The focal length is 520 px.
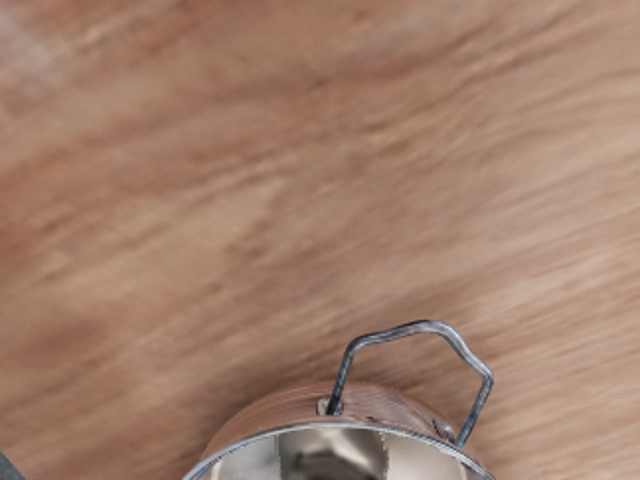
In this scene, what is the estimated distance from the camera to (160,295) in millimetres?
136

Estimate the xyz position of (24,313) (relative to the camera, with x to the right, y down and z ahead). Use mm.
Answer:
(-81, 21, 139)

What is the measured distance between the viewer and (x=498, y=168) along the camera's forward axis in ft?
0.416

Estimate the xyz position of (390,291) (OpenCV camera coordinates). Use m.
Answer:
(0.018, 0.014, 0.135)

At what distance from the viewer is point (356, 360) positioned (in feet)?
0.460

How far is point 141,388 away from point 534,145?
0.121 metres

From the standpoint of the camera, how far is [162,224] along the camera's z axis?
13.2cm

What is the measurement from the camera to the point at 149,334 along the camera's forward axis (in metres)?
0.139

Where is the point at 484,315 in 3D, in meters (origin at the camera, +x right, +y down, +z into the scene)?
(0.043, 0.021, 0.136)

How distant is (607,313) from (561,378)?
21 mm

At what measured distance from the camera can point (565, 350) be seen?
5.44 inches

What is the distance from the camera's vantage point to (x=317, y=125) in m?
0.125

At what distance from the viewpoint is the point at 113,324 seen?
13.9 centimetres

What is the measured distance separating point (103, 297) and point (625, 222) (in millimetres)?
133

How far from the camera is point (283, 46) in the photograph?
4.78 inches

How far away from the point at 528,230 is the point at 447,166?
0.026 meters
